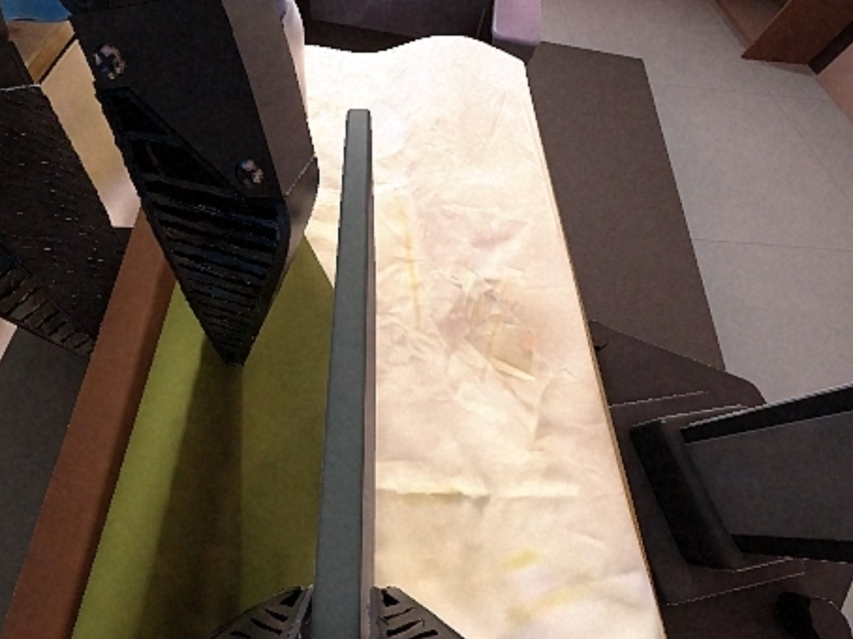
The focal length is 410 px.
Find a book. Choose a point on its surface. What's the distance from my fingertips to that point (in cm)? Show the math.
Where the fingertips would meet: pixel (343, 604), depth ≈ 7.4 cm
Book: pixel (87, 502), depth ≈ 7.7 cm
Forward = object depth − fingertip depth = 7.7 − 7.4 = 0.3 cm
Right of the fingertips ≈ -4.9 cm
Down from the fingertips ≈ -1.7 cm
Distance = √(forward² + right² + down²) = √(0.3² + (-4.9)² + (-1.7)²) = 5.2 cm
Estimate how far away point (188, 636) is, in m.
0.081
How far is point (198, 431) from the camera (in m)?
0.090
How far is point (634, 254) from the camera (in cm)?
121.6
